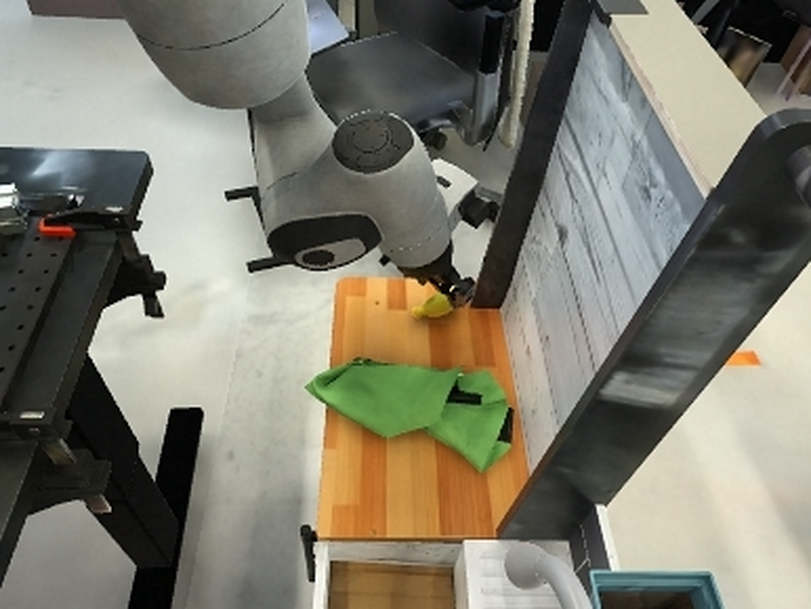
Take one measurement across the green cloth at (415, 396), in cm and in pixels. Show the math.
Actual span ≈ 23.9 cm
Opposite edges: (332, 367), (512, 431)
Span in pixels = √((512 − 332)² + (431 − 367)²) = 191 px
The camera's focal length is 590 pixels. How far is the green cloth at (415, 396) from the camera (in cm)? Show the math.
Depth = focal length × actual span / span in pixels = 590 × 23.9 / 191 = 73.8 cm
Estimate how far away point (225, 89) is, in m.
0.369
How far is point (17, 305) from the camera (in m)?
0.591
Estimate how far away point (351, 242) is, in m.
0.560
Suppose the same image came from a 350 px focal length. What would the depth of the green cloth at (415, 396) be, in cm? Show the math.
Depth = focal length × actual span / span in pixels = 350 × 23.9 / 191 = 43.8 cm
